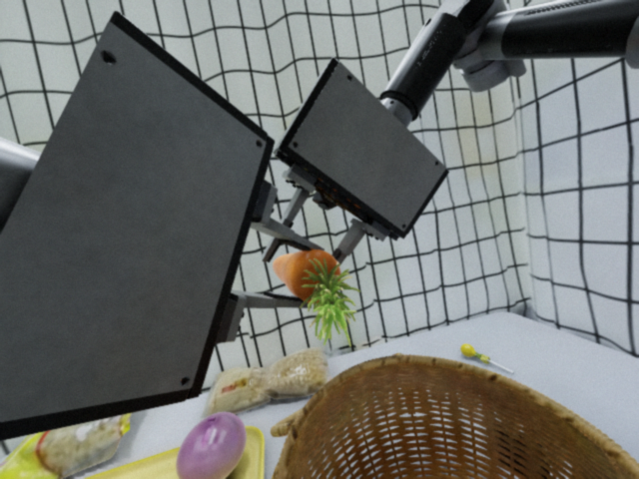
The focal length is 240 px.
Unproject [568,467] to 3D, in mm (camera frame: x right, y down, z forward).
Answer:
(191, 175, 181)

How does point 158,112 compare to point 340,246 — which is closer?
point 158,112

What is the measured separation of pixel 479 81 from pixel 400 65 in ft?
0.34

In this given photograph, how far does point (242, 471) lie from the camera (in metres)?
0.30

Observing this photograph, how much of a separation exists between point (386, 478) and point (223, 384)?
30.4cm

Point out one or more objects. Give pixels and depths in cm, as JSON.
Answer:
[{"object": "yellow lollipop", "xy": [466, 350], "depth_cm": 42.9}, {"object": "purple onion", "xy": [223, 430], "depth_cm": 29.4}, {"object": "wicker basket", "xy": [514, 452], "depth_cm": 22.0}, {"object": "orange carrot", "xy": [316, 267], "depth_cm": 18.3}]

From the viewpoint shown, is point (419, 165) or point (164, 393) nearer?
point (164, 393)

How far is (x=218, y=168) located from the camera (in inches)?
4.85

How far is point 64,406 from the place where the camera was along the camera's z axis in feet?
0.28

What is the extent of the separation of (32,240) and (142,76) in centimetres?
7.3

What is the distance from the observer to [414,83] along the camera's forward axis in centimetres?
20.8

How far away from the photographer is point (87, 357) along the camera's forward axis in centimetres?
8.9

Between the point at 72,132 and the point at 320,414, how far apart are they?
0.26 m

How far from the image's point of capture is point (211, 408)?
16.09 inches

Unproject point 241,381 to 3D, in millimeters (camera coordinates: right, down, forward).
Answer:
(-142, 257, 427)

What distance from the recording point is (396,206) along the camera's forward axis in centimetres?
23.2

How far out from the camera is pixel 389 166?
0.719ft

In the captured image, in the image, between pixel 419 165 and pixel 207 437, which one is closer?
pixel 419 165
